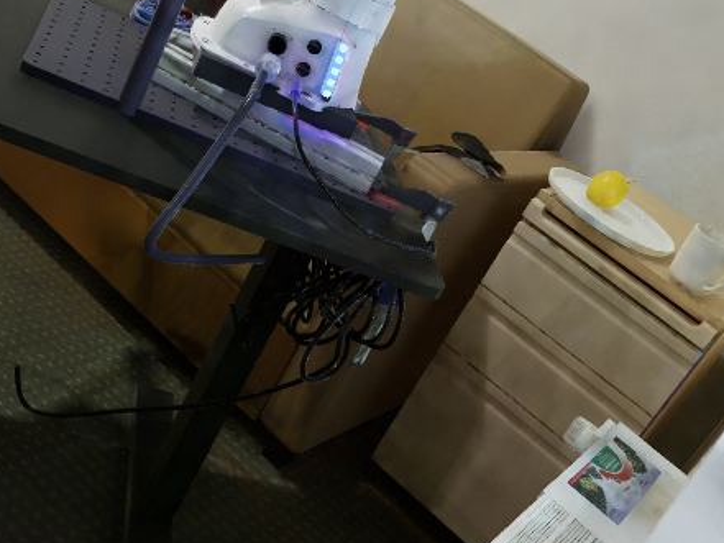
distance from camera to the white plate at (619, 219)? 1.73 m.
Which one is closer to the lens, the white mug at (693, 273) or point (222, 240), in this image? I'd say the white mug at (693, 273).
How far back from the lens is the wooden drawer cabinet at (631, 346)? Roughly 1.59 m.
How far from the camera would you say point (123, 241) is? 1.99 m, roughly.
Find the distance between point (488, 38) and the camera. Looks like 2.15 m.
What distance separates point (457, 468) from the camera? I'd estimate 1.81 m.
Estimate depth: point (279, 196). The camera is 1.07 m from point (279, 196).
